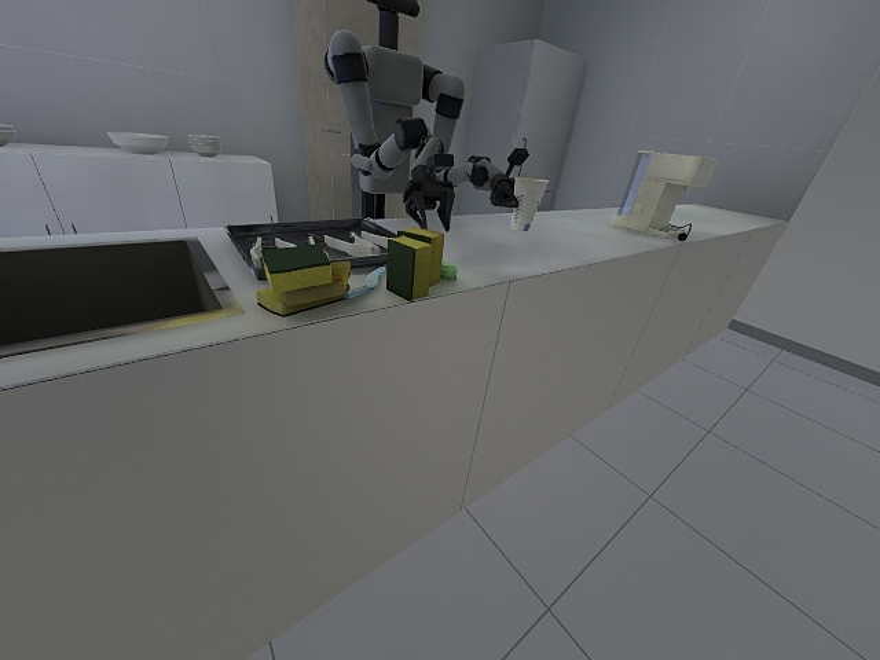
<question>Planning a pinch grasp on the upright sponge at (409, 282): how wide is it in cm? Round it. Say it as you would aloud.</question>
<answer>eight centimetres</answer>
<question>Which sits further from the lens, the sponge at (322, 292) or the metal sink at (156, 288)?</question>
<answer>the metal sink</answer>
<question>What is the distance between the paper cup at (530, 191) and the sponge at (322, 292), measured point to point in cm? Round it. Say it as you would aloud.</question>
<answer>sixty-two centimetres</answer>
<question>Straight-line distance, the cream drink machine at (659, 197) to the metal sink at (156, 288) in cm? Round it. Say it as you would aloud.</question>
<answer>one hundred sixty centimetres</answer>
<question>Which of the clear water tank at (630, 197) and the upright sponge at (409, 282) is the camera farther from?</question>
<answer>the clear water tank</answer>
